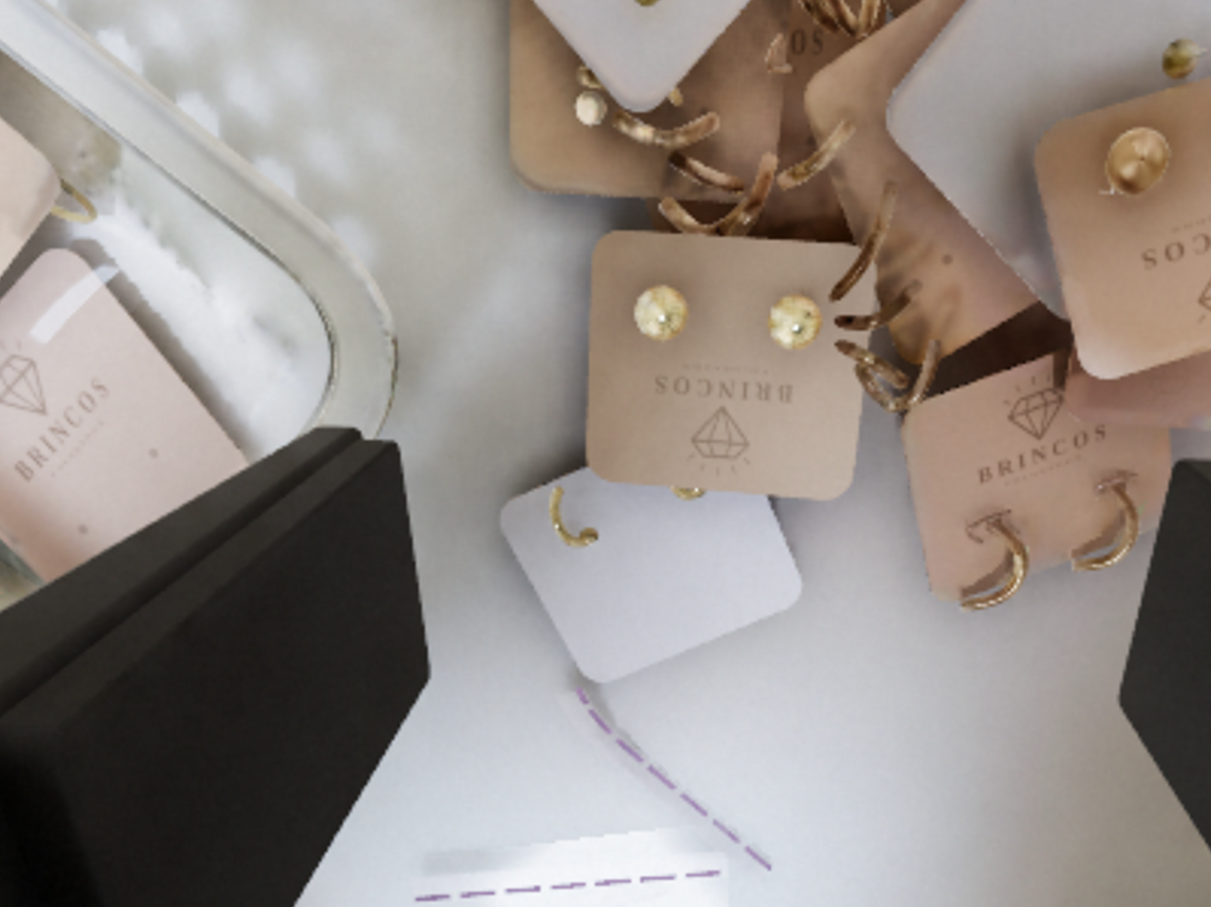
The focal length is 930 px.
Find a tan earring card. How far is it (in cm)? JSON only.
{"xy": [736, 377], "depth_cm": 16.8}
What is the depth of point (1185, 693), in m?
0.07
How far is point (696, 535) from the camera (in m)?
0.18
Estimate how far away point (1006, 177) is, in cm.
14.4
